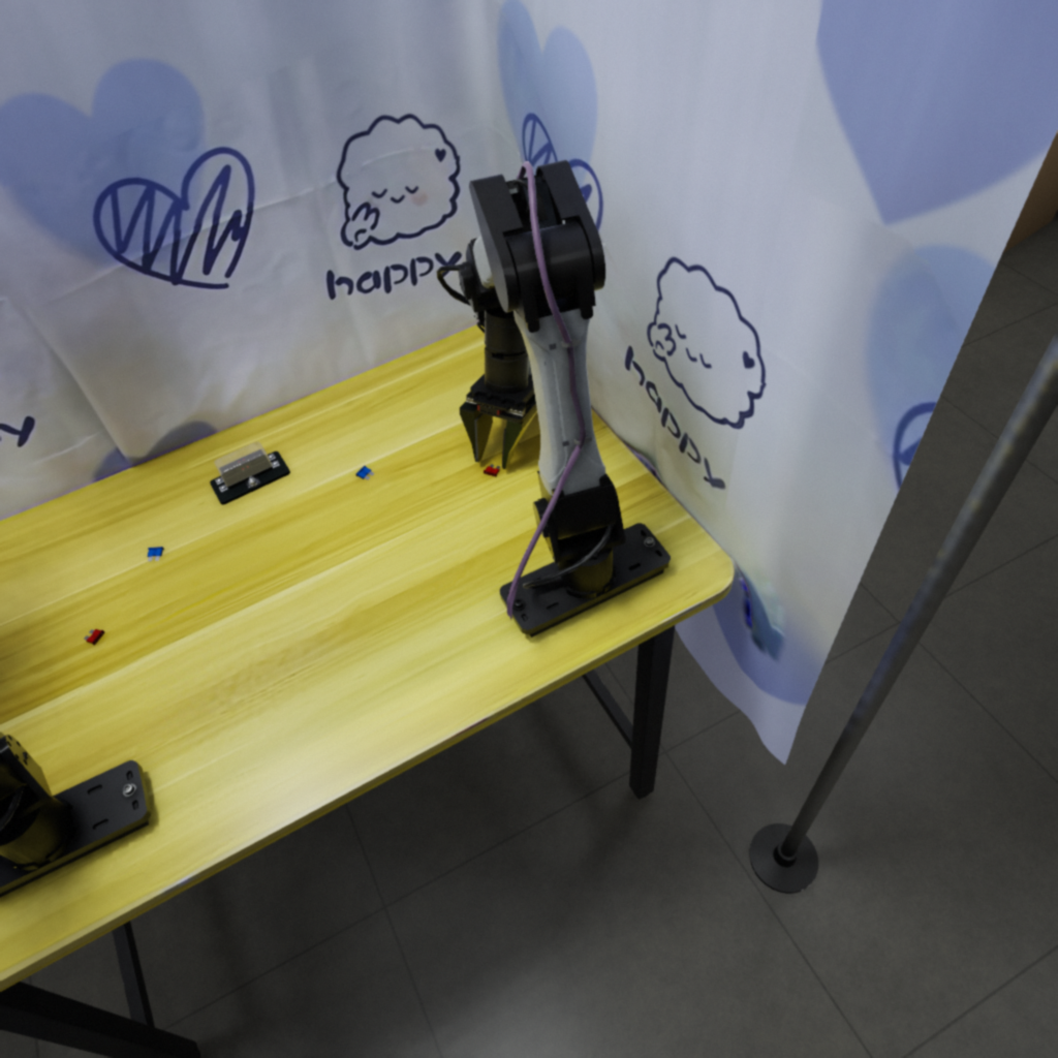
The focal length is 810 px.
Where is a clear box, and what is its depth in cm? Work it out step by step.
Location: (228, 469)
Opposite edges: (220, 473), (266, 452)
Span in the image = sqrt((266 - 220)**2 + (473 - 452)**2) = 51 px
Physical span ~ 6.6 cm
Depth = focal length * physical span / span in the image = 810 * 6.6 / 51 = 104.8 cm
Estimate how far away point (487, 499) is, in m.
1.063
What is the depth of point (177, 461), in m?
1.151
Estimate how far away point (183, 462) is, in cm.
114.8
